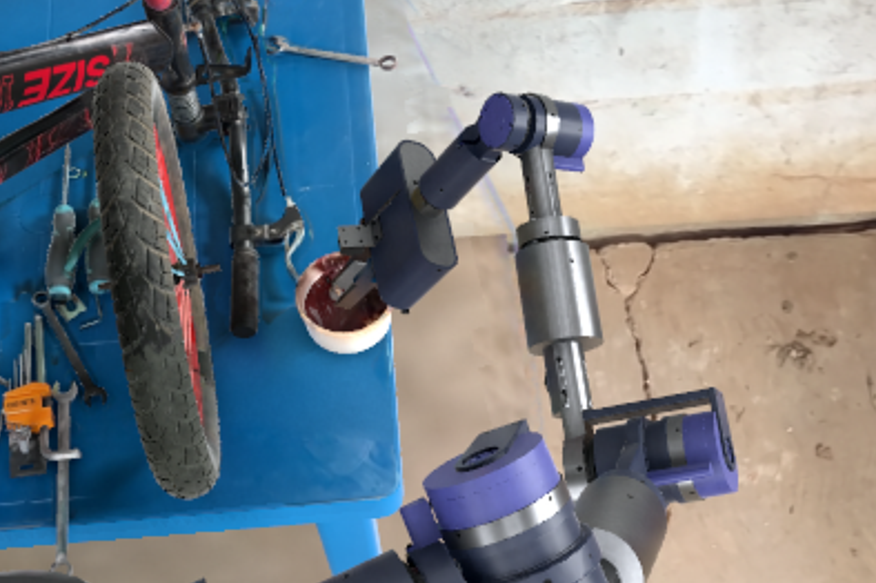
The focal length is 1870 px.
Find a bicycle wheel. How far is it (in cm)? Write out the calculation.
Position in the image: (134, 159)
Opposite edges: (152, 71), (166, 491)
Size in pixels = √((166 − 152)² + (491 − 71)²) = 420 px
True size ≈ 40.4 cm
Distance from the camera = focal length × true size / size in pixels = 1870 × 40.4 / 420 = 179.9 cm
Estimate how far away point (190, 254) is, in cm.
205.7
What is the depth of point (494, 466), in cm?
130.8
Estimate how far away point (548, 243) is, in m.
1.77
